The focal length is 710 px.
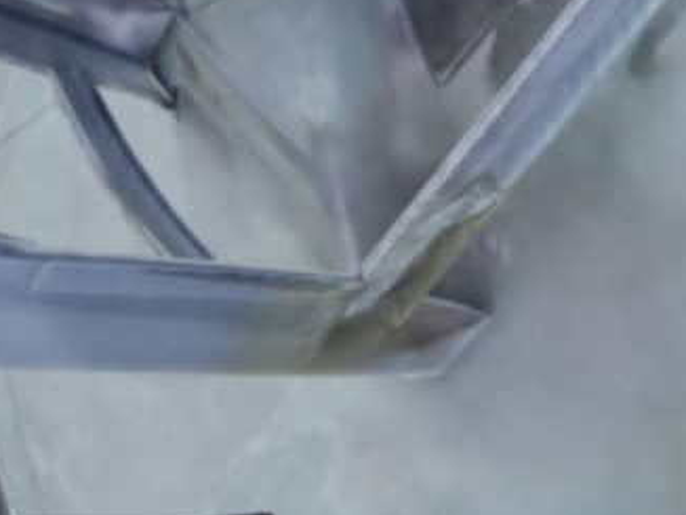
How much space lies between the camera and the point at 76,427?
707mm

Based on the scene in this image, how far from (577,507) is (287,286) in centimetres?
27.1

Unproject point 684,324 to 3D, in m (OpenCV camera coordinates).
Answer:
(0.197, 0.041, 0.375)

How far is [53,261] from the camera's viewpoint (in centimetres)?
18.4

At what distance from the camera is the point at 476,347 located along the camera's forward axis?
45.0cm

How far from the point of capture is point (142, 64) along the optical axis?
59.4cm

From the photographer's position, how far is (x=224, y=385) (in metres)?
0.577

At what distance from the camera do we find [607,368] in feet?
1.323

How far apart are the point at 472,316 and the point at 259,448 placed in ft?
0.766

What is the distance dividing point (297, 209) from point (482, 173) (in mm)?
246

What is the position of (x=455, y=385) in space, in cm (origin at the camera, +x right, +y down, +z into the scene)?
(7.3, 8.5, 46.0)

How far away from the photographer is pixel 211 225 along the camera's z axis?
574 millimetres

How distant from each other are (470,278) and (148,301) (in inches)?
10.43

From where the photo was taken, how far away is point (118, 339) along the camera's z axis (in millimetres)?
233

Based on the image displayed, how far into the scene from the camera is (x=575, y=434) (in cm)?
41.6

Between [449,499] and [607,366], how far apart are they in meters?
0.150

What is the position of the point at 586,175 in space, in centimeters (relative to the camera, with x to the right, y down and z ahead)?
(14.5, -5.0, 40.4)
